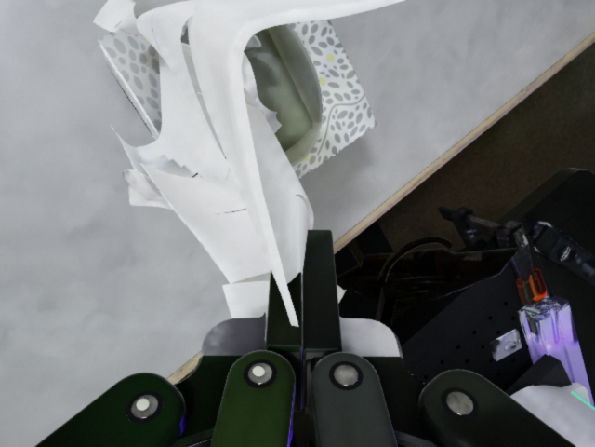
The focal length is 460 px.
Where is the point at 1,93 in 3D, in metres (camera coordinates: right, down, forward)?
(-0.200, -0.088, 0.313)

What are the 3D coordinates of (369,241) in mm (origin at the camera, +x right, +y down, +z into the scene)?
(189, 48, 1213)

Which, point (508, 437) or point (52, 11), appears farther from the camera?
point (52, 11)

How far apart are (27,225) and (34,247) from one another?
1.7 centimetres

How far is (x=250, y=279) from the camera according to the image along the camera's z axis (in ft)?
0.561

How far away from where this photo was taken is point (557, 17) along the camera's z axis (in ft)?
1.513

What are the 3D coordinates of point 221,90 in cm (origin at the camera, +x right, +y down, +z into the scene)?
(-1.2, -2.2, 7.5)

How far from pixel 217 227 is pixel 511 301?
1.497 feet

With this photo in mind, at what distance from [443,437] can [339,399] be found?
0.017 metres

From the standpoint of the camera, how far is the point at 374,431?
7.1cm

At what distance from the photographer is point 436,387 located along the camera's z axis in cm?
7.6

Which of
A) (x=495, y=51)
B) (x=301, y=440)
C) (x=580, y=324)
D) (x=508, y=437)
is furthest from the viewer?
(x=580, y=324)

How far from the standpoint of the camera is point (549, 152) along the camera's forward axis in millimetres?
1502

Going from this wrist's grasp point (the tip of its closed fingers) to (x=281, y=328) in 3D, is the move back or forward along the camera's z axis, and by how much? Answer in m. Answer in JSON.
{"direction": "back", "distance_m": 0.033}

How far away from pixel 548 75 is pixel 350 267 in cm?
63.4

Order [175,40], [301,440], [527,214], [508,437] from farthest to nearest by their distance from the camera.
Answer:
[527,214], [301,440], [175,40], [508,437]

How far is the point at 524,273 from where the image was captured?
0.503 metres

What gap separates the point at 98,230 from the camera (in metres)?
0.354

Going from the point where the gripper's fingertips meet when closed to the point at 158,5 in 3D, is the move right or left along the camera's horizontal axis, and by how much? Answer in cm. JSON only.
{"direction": "left", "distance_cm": 4.8}

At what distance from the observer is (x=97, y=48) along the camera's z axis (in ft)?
1.072

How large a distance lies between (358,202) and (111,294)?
227 millimetres

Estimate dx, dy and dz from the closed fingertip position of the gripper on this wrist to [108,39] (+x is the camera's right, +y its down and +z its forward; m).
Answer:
(-0.089, -0.097, 0.093)

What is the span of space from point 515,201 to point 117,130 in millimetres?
1426

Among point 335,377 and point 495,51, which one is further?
point 495,51

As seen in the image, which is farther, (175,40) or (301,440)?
(301,440)

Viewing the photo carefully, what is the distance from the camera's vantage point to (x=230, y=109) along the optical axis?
2.91 inches

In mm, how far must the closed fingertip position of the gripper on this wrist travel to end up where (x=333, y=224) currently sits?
303
